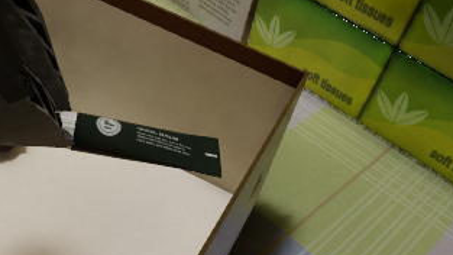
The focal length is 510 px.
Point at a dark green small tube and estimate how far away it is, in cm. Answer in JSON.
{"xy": [112, 135], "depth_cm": 20.5}
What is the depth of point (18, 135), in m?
0.168
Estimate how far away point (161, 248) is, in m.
0.325
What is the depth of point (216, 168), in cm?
21.8
